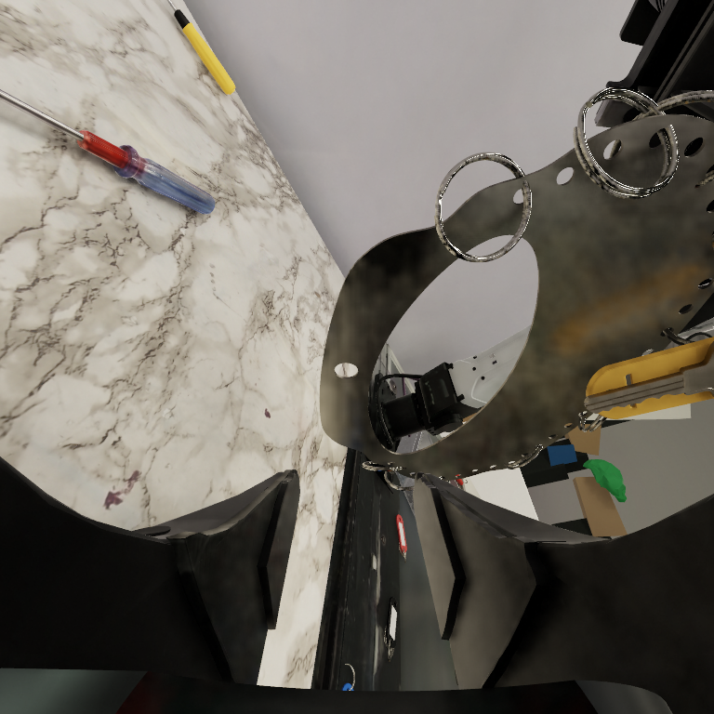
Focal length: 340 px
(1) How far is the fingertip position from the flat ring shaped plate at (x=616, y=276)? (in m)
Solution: 0.102 m
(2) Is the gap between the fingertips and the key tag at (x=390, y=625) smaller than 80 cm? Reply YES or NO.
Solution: YES
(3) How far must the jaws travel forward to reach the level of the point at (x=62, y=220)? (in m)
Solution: 0.145 m
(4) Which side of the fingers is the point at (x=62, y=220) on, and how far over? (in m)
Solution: left: 0.187 m
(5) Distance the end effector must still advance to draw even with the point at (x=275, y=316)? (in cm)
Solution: 28.6 cm
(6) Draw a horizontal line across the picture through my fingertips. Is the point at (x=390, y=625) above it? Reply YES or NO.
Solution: NO
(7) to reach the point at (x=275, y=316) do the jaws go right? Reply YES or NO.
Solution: NO
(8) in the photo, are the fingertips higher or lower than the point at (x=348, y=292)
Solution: lower
